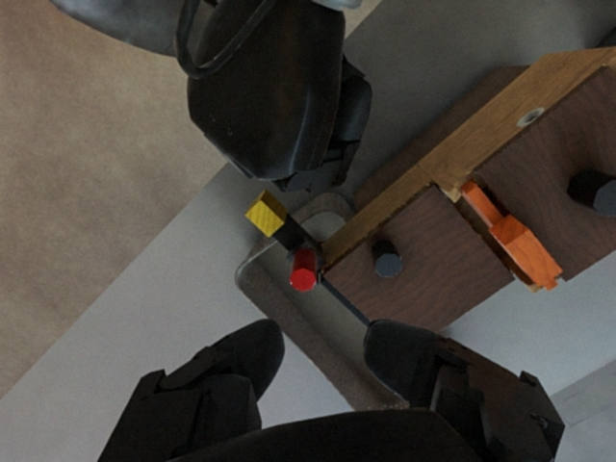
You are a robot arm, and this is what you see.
Estimate how far from the lens the peg near [301, 277] is.
Approximately 0.209 m
For this image, determine the depth of the board near [538, 257].
Approximately 0.168 m
Camera distance of the dark brown wooden slab near [429, 236]?
Approximately 0.214 m
Give me the direct distance from the peg near [301, 277] to the dark brown wooden slab near [429, 236].
Approximately 0.076 m
Is point [428, 402] in front of point [498, 324], as seen from the camera?
Yes
the depth at point [576, 319]?
Approximately 0.360 m
Kindly provide the distance between the board near [538, 257] and point [498, 324].
Approximately 0.228 m
Depth reading at point [541, 278]?
Approximately 0.172 m
